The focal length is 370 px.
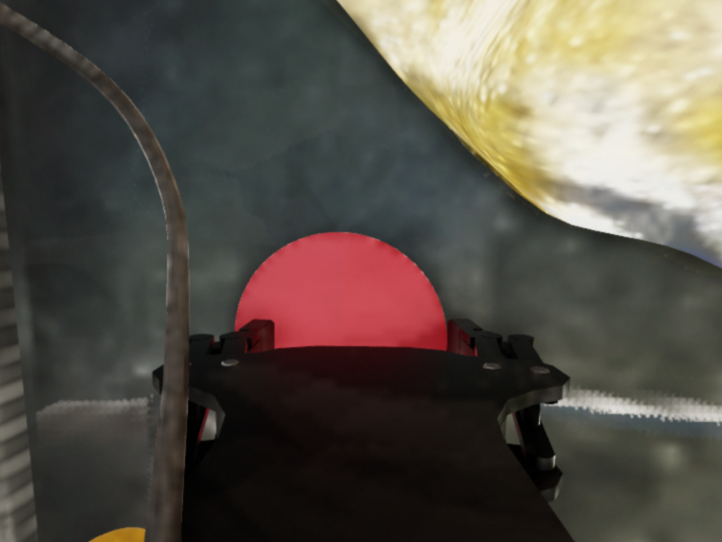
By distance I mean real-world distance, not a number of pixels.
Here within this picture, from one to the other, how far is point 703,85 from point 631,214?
0.144 feet

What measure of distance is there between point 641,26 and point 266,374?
0.508 feet

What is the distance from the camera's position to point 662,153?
4.91 inches

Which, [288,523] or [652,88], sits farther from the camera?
[652,88]

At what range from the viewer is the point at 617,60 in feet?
0.397

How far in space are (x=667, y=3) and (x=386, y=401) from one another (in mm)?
154

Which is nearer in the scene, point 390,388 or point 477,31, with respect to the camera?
point 390,388

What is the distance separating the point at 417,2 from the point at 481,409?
0.138 m

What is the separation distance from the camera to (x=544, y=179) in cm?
13.2

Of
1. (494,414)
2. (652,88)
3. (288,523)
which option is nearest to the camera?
(288,523)

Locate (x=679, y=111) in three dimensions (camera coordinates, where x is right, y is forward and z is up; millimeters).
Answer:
(103, 122, 51)

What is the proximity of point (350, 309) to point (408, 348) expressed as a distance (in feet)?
0.187

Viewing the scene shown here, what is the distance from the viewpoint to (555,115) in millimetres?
123

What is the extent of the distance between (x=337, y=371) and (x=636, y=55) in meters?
0.136

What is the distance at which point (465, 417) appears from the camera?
0.062m

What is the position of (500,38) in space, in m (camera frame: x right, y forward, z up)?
(0.046, 0.124, 0.076)

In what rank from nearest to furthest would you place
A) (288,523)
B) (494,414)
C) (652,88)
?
(288,523) → (494,414) → (652,88)

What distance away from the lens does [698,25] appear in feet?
0.399

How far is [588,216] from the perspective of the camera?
0.139 meters

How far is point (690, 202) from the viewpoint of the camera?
13.3cm

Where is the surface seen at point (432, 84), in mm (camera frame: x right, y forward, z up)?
(26, 136, 67)

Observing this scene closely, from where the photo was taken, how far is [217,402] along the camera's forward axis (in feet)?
0.217

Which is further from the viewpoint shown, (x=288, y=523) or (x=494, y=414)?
(x=494, y=414)
